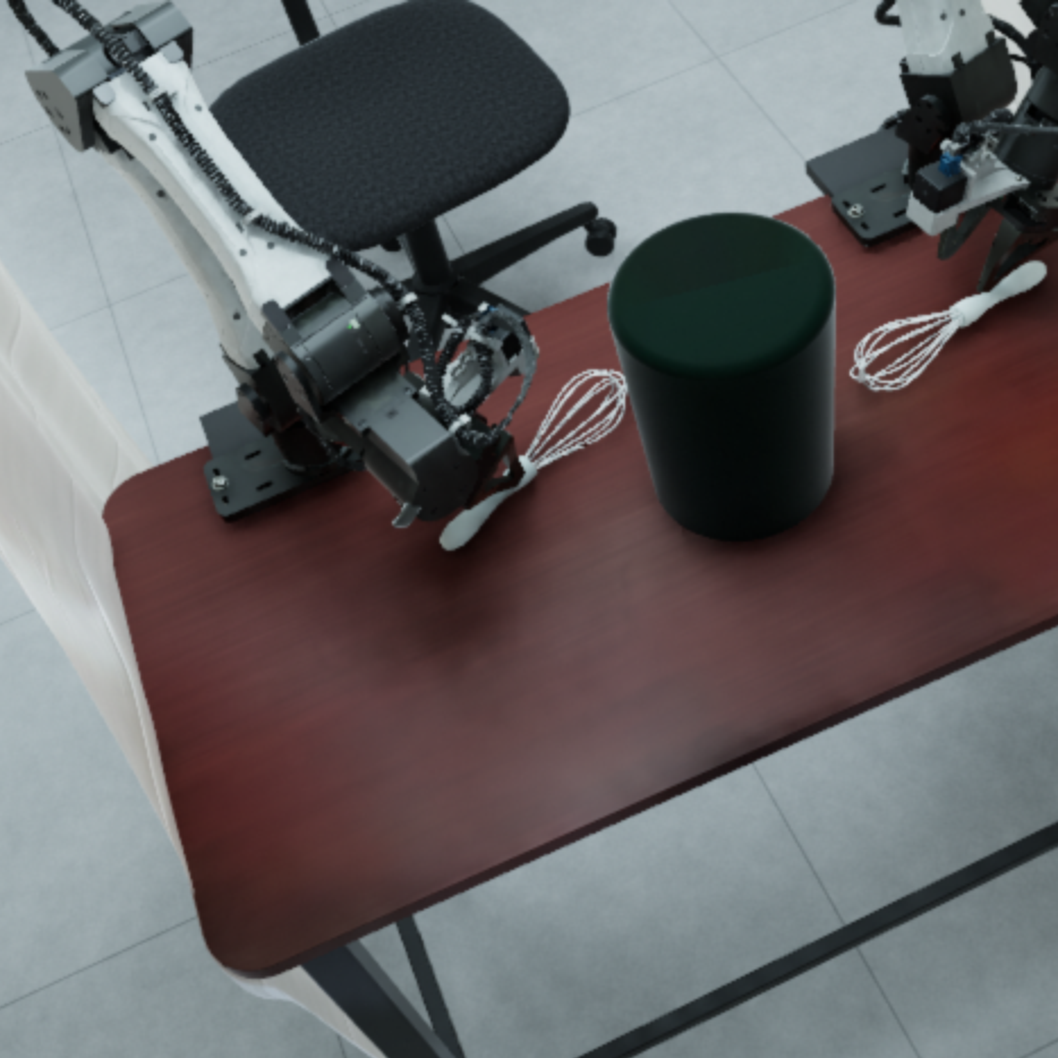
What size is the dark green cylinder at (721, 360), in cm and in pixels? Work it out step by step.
Real span ~ 25.4 cm
Endpoints: (721, 212), (721, 541)
Span in pixels = 541 - 212 = 329 px
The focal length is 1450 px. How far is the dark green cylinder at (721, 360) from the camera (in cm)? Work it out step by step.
Depth = focal length * real span / span in pixels = 1450 * 25.4 / 329 = 111.9 cm
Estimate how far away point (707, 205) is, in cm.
248.5
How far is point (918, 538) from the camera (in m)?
1.13
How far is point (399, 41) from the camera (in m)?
2.06
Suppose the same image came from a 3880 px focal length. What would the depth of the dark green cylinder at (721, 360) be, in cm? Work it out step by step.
Depth = focal length * real span / span in pixels = 3880 * 25.4 / 329 = 299.6 cm
